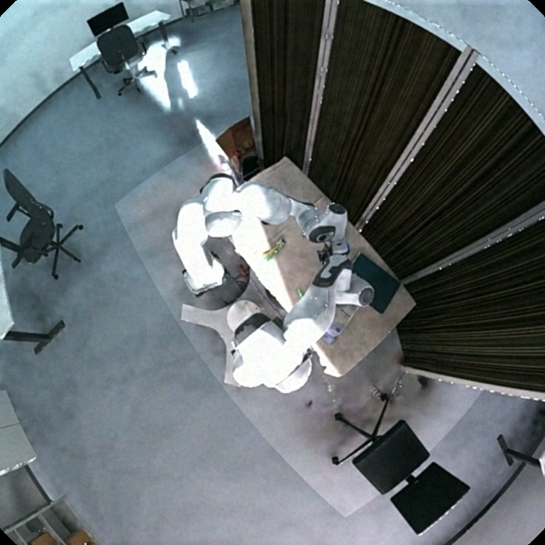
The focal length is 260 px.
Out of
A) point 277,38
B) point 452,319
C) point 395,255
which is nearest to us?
point 277,38

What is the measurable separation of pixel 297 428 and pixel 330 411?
29.1cm

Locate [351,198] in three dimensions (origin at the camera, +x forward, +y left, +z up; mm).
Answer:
(1670, -546, 511)

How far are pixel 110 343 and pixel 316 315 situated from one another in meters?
2.08

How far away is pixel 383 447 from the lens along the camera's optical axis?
1.26 m

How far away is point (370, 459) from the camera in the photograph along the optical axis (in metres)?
1.24

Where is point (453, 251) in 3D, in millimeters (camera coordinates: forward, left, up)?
(1066, -903, 105)

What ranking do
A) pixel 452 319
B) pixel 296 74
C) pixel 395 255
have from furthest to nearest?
pixel 395 255 → pixel 452 319 → pixel 296 74

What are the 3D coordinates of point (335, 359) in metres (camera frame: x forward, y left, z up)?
(1.245, -0.322, -0.446)

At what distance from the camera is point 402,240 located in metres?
1.44

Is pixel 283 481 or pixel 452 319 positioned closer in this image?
pixel 452 319

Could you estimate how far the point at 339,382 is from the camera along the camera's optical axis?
1834 millimetres

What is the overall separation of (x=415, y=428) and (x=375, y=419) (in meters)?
0.44

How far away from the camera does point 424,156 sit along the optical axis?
93.3cm

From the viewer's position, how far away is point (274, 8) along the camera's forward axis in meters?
0.68

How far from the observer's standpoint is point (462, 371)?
43.65 inches

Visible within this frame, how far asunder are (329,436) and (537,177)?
208.1 centimetres

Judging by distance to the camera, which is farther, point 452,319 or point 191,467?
point 191,467

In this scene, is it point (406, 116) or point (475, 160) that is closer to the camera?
point (475, 160)

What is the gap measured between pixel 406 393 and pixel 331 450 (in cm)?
77.4

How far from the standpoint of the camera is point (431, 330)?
1396 millimetres

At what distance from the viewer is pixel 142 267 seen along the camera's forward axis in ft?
6.76

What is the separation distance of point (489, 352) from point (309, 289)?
1007 mm
